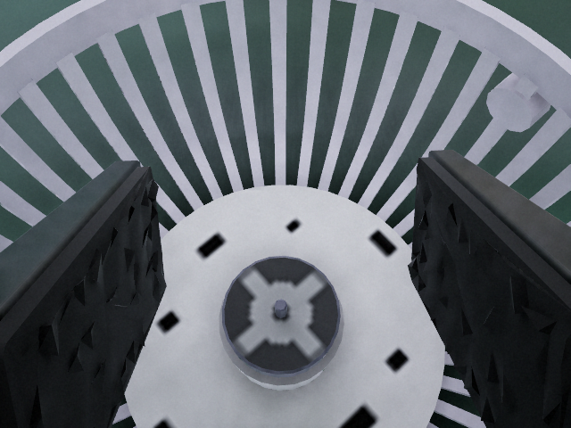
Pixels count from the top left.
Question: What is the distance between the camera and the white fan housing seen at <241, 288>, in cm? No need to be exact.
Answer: about 12 centimeters

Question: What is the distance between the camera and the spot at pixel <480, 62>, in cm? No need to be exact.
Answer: about 13 centimeters

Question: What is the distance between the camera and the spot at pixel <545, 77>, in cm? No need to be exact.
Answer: about 12 centimeters

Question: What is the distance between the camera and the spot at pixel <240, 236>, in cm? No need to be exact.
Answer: about 16 centimeters

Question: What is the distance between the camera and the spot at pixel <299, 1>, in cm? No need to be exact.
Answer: about 20 centimeters

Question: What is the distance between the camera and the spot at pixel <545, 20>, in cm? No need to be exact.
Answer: about 19 centimeters

